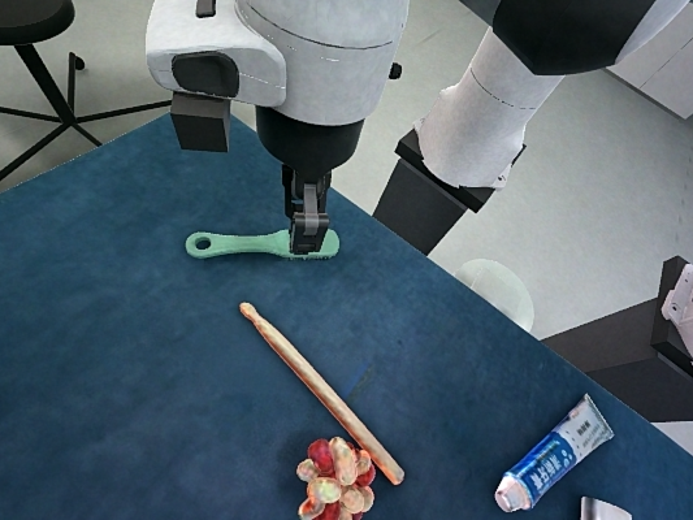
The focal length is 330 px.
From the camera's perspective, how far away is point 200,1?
17.2cm

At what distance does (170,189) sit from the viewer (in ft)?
1.397

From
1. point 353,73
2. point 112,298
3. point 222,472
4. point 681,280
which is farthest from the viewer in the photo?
point 681,280

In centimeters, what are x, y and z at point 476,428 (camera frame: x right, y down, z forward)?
(14.8, 19.0, 36.2)

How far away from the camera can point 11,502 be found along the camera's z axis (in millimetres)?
271

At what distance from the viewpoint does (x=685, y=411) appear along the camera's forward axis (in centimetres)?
49.2

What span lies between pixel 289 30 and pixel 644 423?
584 millimetres

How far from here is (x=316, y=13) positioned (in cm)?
14.3

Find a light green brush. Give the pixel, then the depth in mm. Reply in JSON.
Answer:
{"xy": [265, 242], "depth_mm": 393}

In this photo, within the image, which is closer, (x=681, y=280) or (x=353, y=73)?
(x=353, y=73)

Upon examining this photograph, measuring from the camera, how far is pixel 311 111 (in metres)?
0.184

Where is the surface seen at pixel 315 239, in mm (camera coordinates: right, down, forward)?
(-24, -16, 266)

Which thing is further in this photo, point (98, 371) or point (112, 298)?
point (112, 298)

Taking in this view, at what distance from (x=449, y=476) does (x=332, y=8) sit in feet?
1.311

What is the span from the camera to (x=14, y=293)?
339mm

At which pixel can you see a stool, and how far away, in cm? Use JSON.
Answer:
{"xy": [43, 18], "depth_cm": 90.3}

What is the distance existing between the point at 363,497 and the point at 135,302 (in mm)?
287

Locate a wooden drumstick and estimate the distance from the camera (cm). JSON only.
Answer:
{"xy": [320, 384], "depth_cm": 33.8}

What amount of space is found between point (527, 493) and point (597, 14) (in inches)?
15.15

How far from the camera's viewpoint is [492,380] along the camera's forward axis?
0.392 m
